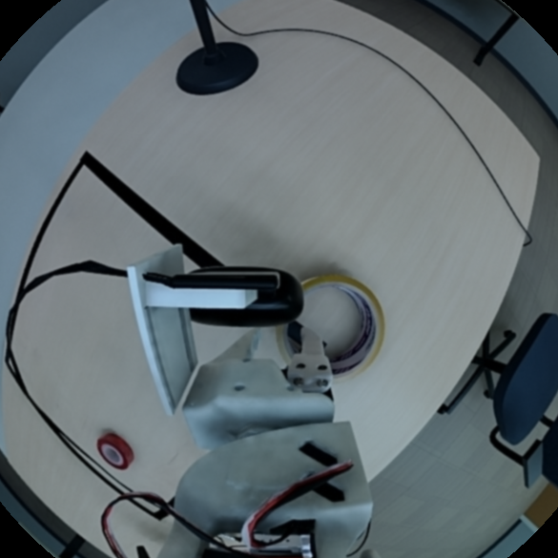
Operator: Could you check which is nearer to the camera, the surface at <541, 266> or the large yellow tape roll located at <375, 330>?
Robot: Closer: the large yellow tape roll located at <375, 330>
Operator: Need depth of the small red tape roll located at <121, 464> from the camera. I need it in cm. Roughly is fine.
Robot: Roughly 22 cm.
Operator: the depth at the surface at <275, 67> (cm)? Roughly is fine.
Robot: Roughly 25 cm from the viewpoint.
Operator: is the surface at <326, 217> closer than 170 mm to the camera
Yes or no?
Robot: No.
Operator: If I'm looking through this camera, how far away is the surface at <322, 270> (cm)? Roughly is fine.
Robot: 24 cm from the camera.
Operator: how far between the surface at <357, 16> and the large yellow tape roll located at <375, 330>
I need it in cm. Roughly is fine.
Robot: Just about 54 cm.
